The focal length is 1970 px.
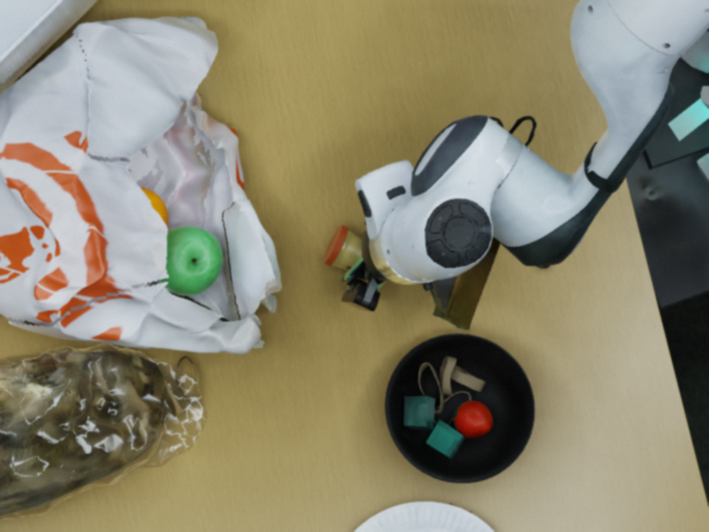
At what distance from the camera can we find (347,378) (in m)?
2.30

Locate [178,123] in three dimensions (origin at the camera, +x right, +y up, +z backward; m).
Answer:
(-0.205, 0.167, -2.307)

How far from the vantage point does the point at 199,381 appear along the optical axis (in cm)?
228.2

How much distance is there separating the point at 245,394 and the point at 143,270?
0.694ft

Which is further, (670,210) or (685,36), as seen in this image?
(670,210)

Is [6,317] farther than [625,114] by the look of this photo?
Yes

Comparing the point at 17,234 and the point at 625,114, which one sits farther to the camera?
the point at 17,234

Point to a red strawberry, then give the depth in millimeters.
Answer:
(471, 419), 2252 millimeters

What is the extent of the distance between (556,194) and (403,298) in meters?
0.35

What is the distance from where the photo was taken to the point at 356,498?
227.4 centimetres

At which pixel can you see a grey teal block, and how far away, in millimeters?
(421,417), 2253 millimeters

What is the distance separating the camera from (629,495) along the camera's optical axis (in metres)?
2.30

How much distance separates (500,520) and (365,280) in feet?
1.05

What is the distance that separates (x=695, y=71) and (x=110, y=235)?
0.82 m

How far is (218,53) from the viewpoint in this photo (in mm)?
2349

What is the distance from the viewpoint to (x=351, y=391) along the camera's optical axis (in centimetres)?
229.4

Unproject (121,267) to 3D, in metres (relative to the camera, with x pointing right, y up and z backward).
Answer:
(-0.255, -0.002, -2.160)

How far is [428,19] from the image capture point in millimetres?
2376

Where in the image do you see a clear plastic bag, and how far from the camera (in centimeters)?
(83, 414), 217.8 centimeters

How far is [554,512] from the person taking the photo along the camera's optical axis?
2289 millimetres
